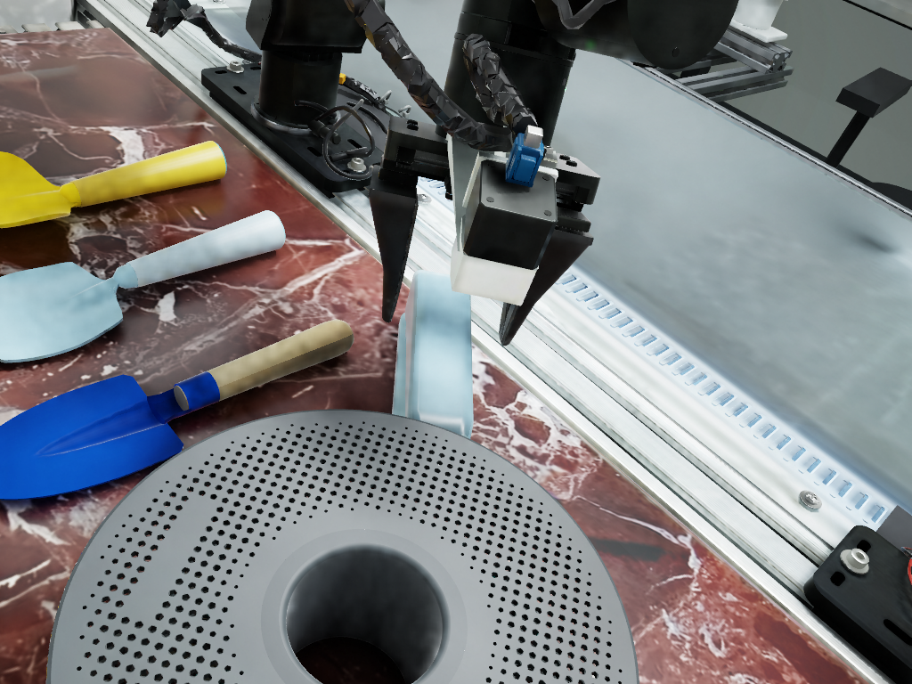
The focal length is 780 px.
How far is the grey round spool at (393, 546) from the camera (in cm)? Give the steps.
Physical size ~ 19.0 cm
Edge pixels: (85, 546), (594, 546)
Size in the image = 594 - 85 = 509 px
Depth = focal length * physical size / size in the image = 780 * 19.0 / 509 = 29.1 cm
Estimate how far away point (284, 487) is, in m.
0.307
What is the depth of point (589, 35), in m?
0.306
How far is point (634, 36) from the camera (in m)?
0.283
